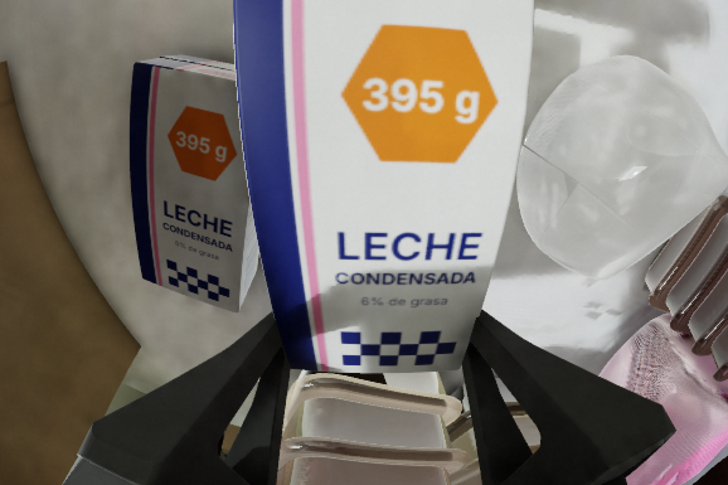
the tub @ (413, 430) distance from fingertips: 13 cm.
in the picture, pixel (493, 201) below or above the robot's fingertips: Above.
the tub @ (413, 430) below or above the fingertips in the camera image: Below.
